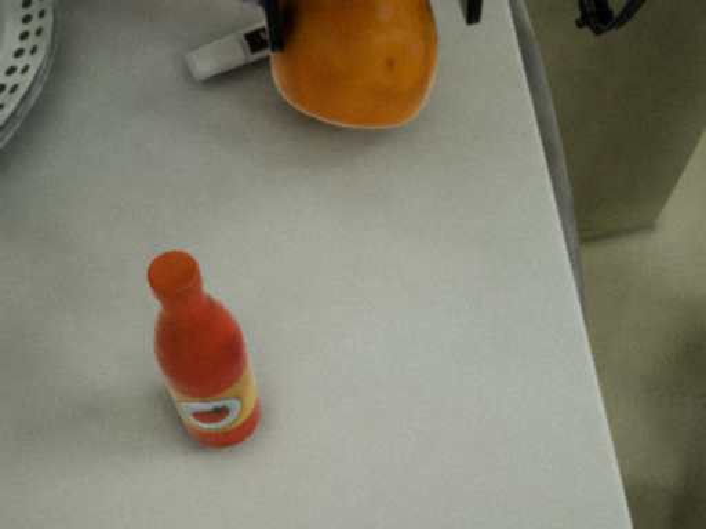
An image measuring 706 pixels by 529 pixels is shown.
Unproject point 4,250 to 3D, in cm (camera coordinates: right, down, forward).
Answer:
(-16.3, -0.7, 41.8)

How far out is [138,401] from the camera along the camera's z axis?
374 mm

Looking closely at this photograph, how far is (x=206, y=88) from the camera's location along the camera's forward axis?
472mm

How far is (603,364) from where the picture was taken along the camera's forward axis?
1325mm

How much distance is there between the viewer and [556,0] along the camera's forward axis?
0.975 m

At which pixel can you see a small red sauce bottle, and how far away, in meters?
[215,338], 0.300 meters

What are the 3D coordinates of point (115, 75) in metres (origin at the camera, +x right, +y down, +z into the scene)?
(-0.128, -0.102, 0.480)

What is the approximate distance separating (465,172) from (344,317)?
0.328ft

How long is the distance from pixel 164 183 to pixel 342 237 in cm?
9.4

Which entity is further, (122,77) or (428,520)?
(122,77)

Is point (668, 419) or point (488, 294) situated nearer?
point (488, 294)

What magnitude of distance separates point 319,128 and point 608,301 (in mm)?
1025

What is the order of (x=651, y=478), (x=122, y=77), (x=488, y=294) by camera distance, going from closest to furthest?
(x=488, y=294), (x=122, y=77), (x=651, y=478)

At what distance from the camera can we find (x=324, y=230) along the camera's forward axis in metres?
0.420

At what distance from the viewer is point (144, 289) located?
15.91 inches

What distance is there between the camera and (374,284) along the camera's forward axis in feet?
1.321

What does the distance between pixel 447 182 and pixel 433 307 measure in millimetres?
71

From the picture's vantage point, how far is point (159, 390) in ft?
1.235
